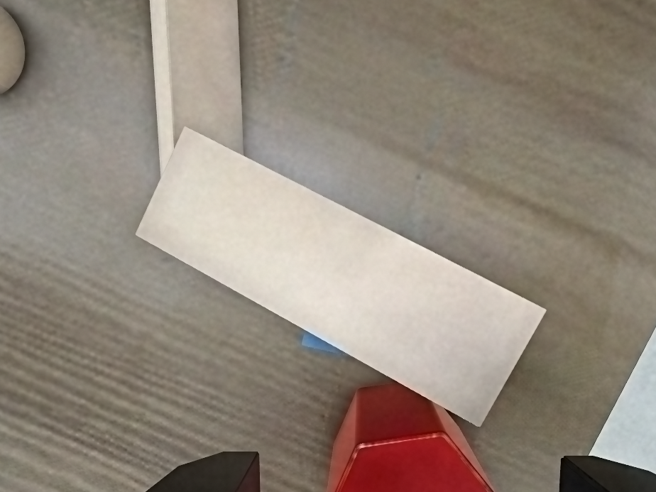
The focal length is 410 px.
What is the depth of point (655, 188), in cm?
13.1
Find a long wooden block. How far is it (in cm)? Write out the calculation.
Location: (233, 236)
Edges: (158, 182), (513, 368)
Size in pixels = sqrt((513 - 158)**2 + (368 - 182)**2) = 401 px
Real size ~ 9.1 cm
Distance from the camera = focal length * real size / size in pixels = 410 * 9.1 / 401 = 9.3 cm
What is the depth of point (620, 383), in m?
0.138
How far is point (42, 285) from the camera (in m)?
0.133
